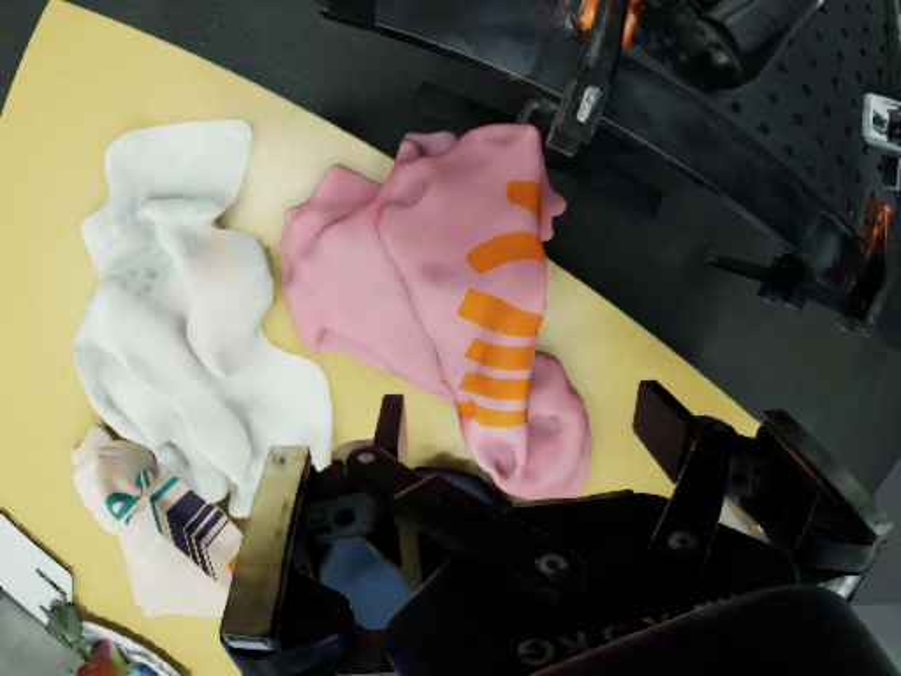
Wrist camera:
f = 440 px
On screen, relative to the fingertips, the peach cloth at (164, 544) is lower.
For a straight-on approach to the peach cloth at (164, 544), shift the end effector 21.3 cm to the left and 12.4 cm down.
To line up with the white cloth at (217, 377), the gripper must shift left.
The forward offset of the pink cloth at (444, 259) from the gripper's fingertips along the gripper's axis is 5.1 cm.
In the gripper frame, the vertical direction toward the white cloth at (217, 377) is down.
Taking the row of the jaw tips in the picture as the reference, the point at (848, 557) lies below it.
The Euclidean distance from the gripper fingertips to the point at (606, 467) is 20.9 cm.
